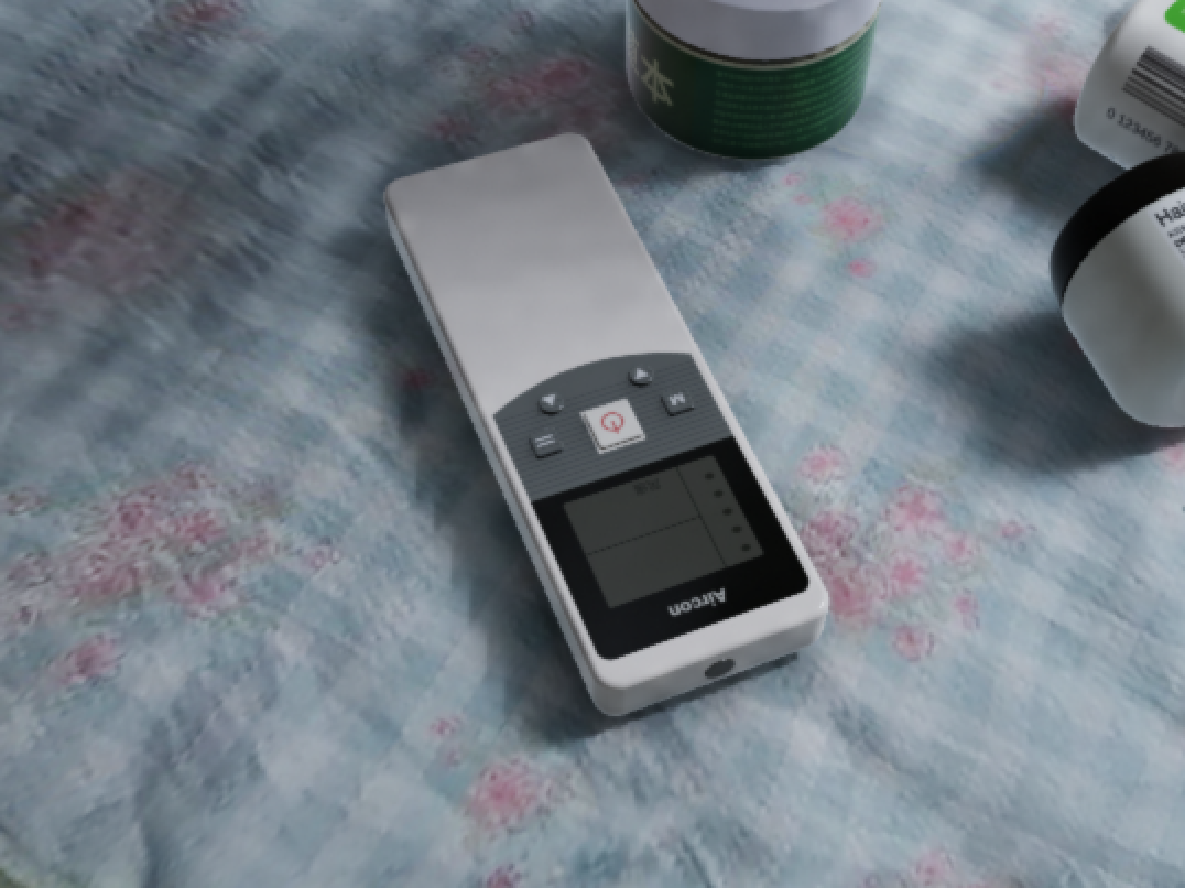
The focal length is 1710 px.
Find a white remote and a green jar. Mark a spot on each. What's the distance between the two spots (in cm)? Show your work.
White remote: at (582, 474), depth ≈ 38.0 cm
Green jar: at (690, 113), depth ≈ 44.8 cm
Gap across the image ≈ 9.8 cm
Depth gap = 44.8 − 38.0 = 6.8 cm
Straight-line distance = √(gap across the image² + depth gap²) = √(9.8² + 6.8²) = 11.9 cm
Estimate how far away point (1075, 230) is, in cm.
40.0
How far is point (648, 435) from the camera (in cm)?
38.6
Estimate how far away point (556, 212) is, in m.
0.42
